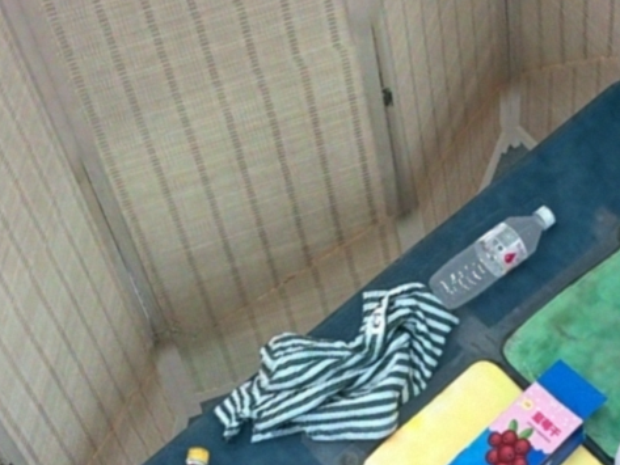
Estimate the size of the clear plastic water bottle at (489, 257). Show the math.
True size ≈ 21.2 cm
Edges: (436, 297), (542, 218)
Size in the image = √((542 - 436)² + (297 - 218)²) = 132 px
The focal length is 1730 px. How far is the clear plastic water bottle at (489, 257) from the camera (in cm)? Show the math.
Depth = focal length × true size / size in the image = 1730 × 21.2 / 132 = 277.8 cm
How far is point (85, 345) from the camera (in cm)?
285.8
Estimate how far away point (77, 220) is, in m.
2.777
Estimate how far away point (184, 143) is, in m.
2.798
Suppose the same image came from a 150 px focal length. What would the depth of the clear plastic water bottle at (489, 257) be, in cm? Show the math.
Depth = focal length × true size / size in the image = 150 × 21.2 / 132 = 24.1 cm
